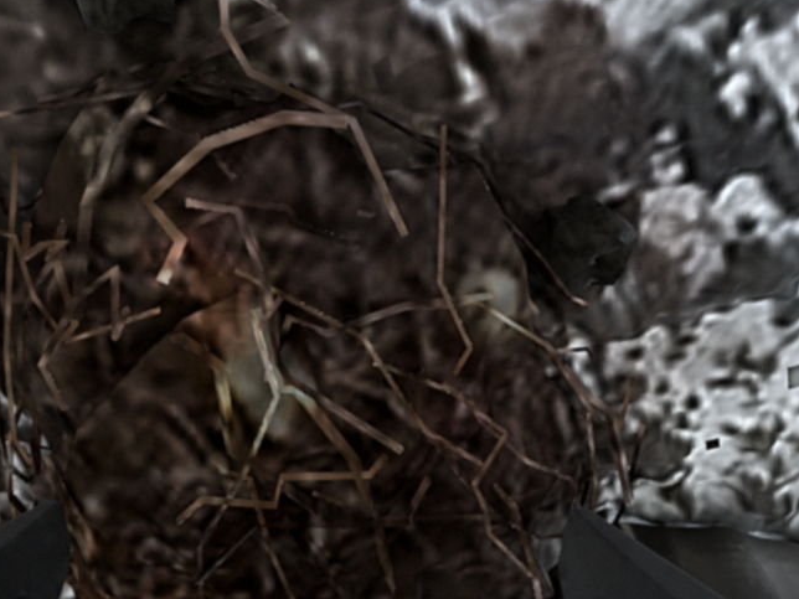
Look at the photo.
Report the distance the point at (92, 71) lies ahead of the fingertips along the gripper's heading. Report lengths in centimeters.
3.3 cm
The point at (92, 71), left or right of the fingertips, and how much, in centimeters?
4.2 cm to the left
Quick one: in the hand's frame, is the point at (776, 550) up or down from the tool line, and how far, in centimeters?
4.0 cm down
What's the spacing between the jaw tips and the point at (495, 340), in centimeters?
4.7 cm
